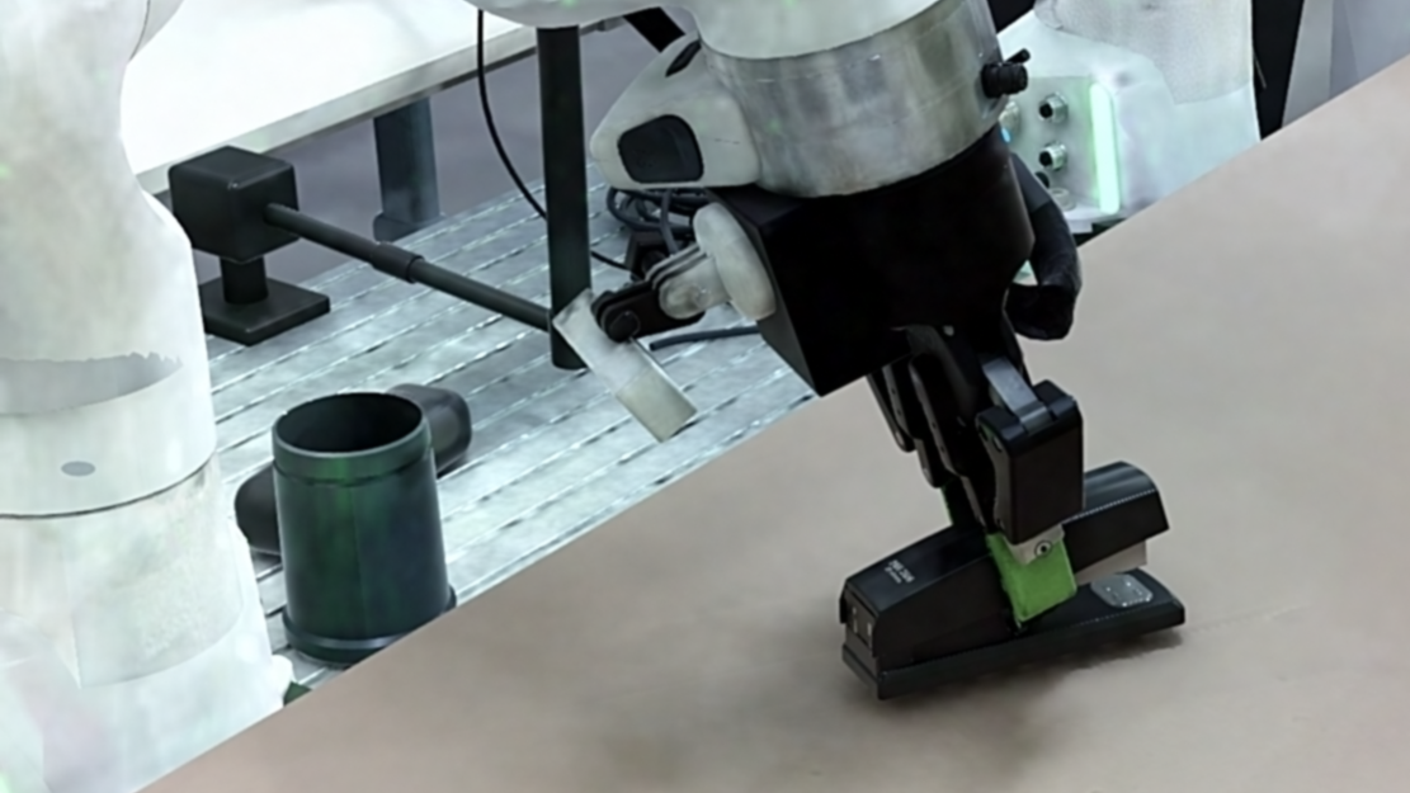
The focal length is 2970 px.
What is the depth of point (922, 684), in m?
1.003
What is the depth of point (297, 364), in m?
1.661
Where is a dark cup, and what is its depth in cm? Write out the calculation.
Position in the image: (343, 547)
Edges: (280, 540), (440, 514)
Apparent size = √((440 - 280)² + (540 - 514)²) = 162 px
Physical size ≈ 7.2 cm
Depth = focal length · physical size / apparent size = 2970 · 7.2 / 162 = 132.0 cm
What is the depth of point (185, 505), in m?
1.128
